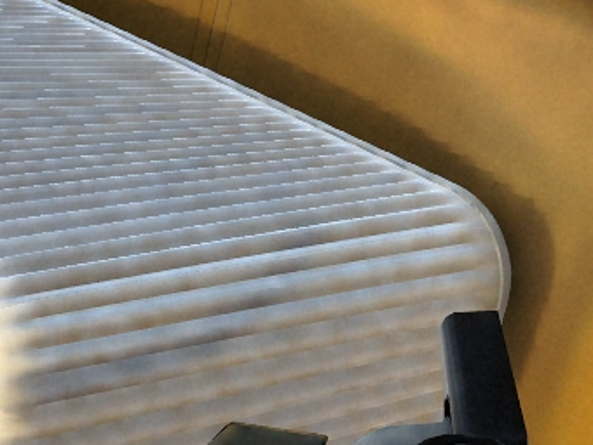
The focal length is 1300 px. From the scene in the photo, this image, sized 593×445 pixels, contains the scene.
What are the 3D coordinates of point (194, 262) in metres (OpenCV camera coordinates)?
(-0.021, 0.008, 0.270)

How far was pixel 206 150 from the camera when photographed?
332mm

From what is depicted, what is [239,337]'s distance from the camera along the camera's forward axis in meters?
0.27

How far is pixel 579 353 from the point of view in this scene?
32.5cm

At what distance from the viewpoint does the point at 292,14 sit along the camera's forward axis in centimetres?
41.9

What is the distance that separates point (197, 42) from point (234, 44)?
1.8 centimetres

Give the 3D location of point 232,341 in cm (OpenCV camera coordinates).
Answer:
(-1.3, 2.5, 27.2)

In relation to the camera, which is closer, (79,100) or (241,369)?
(241,369)

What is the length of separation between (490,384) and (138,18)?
0.34m

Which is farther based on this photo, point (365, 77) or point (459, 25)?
point (365, 77)

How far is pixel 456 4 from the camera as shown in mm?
375

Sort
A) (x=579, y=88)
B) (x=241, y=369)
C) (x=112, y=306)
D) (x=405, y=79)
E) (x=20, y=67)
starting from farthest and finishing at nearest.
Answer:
(x=405, y=79), (x=20, y=67), (x=579, y=88), (x=241, y=369), (x=112, y=306)

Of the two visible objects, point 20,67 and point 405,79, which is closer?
point 20,67

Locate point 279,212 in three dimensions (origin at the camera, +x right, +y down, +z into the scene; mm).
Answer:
(-4, -2, 304)

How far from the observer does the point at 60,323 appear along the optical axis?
239mm

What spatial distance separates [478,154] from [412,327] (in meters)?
0.07

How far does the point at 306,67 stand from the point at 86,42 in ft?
0.22

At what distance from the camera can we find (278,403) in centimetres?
28.8

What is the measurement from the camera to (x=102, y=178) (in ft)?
0.96

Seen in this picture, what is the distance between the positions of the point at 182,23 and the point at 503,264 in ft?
0.55

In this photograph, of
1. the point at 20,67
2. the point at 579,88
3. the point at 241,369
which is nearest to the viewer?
the point at 241,369

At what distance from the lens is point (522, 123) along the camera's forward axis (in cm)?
34.6

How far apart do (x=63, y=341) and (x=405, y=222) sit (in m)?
0.11
